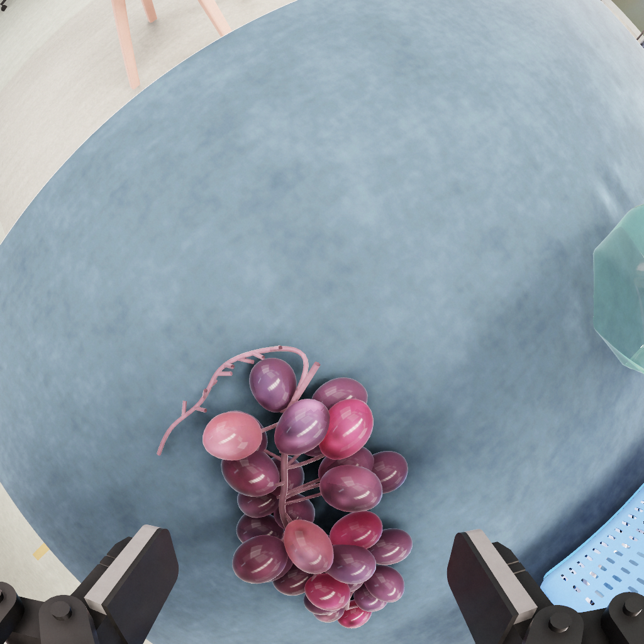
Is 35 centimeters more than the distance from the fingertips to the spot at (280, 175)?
yes
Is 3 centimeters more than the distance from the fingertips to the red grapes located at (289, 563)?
no
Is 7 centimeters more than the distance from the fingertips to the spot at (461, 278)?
no
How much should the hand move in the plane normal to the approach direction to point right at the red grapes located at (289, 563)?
left 1.1 centimeters, then down 3.9 centimeters
